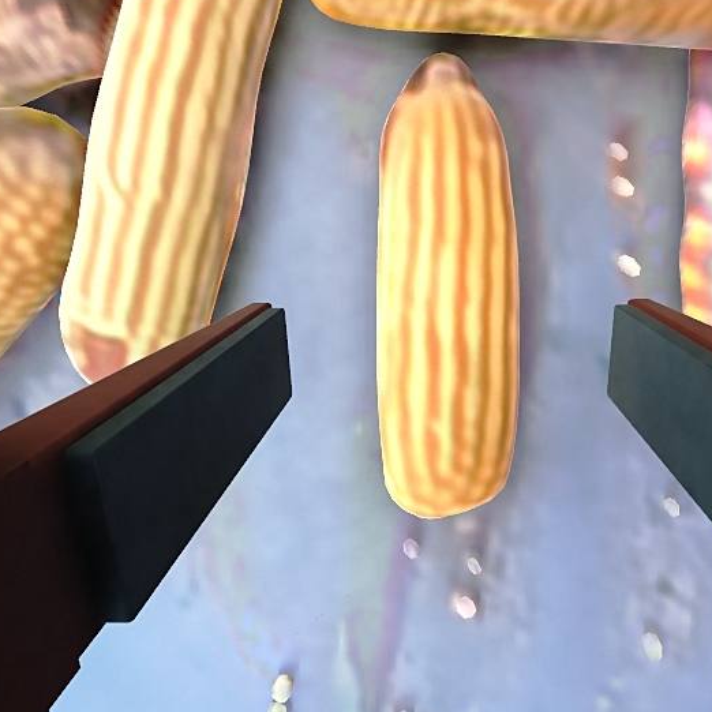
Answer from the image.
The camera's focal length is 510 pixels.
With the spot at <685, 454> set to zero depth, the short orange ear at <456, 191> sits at 8 centimeters.
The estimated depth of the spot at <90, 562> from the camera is 5 centimeters.
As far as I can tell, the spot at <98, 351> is 16 centimeters from the camera.
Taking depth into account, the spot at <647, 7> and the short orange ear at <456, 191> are 8 centimeters apart.
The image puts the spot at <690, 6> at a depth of 13 centimeters.
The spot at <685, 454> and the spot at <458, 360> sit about 8 centimeters from each other.
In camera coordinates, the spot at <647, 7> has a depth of 14 centimeters.
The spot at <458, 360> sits 14 centimeters from the camera.
